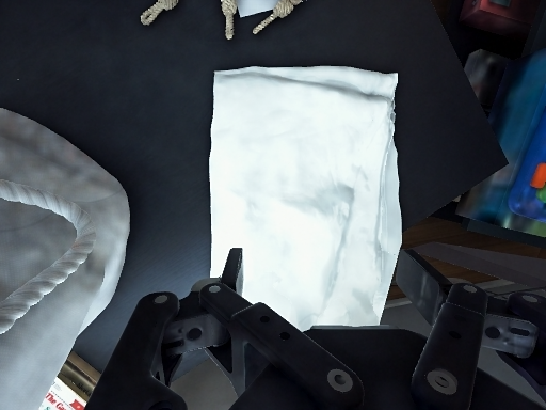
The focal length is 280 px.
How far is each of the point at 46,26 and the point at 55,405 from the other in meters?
0.50

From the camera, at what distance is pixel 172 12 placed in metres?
0.36

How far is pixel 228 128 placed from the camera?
1.204 ft

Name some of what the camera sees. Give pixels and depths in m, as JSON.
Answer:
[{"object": "beige rope", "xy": [161, 2], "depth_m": 0.341}]

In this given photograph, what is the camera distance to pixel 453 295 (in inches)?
4.18

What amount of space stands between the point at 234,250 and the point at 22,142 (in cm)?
31.0

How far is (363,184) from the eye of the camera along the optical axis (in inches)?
15.72

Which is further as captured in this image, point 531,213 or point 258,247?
point 531,213

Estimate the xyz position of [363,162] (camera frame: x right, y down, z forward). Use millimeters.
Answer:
(126, -59, 393)

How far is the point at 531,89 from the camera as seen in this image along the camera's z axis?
48.6 cm

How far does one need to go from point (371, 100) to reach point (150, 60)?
291mm

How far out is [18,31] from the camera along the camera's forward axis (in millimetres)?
348

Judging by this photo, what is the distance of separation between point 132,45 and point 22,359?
1.156ft

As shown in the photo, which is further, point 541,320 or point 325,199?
point 325,199

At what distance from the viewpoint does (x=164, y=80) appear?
368 mm

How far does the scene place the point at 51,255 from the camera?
0.727 ft

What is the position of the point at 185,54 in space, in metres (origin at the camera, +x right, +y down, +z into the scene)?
(-0.114, -0.195, 0.365)
